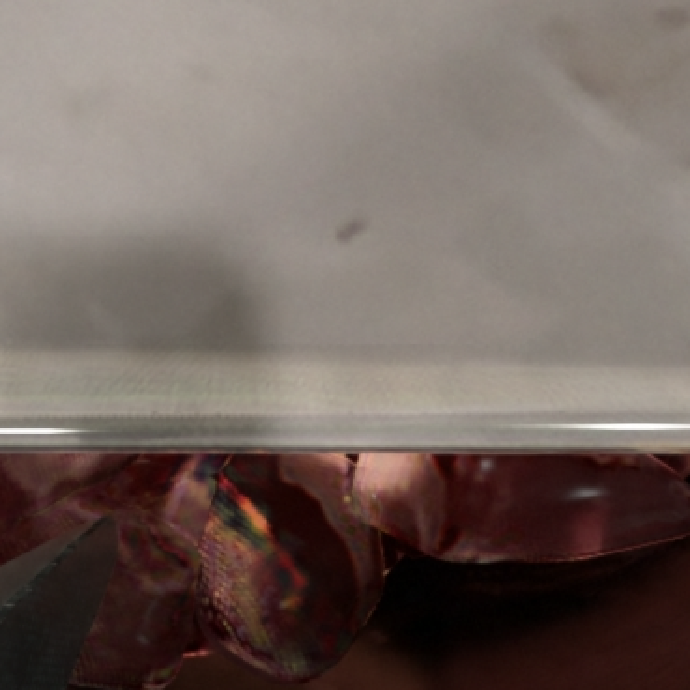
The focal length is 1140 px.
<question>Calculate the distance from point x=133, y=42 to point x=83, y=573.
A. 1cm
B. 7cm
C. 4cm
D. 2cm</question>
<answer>B.</answer>
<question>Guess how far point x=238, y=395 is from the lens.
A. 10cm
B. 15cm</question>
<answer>B.</answer>
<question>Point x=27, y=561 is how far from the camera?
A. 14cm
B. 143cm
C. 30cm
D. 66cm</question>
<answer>A.</answer>
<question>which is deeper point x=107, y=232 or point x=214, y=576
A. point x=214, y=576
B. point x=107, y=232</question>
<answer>A.</answer>
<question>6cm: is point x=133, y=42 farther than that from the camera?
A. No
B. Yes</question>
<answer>B.</answer>
